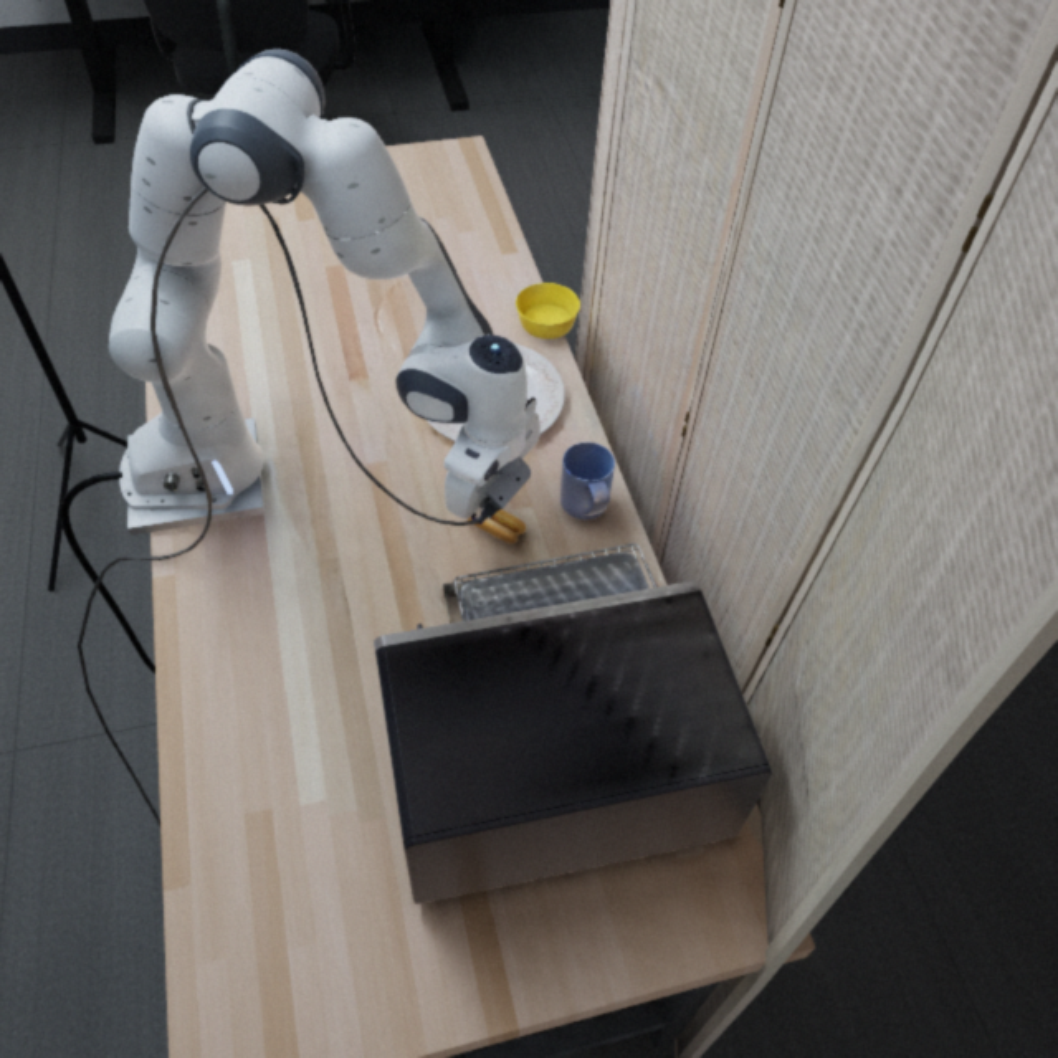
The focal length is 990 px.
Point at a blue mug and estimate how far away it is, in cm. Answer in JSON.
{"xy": [582, 500], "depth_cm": 155.2}
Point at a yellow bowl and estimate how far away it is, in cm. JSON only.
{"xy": [536, 306], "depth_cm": 191.1}
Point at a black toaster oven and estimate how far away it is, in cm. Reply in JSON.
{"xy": [514, 766], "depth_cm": 109.9}
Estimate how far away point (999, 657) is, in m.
0.65
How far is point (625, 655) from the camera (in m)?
1.19
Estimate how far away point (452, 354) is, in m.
1.31
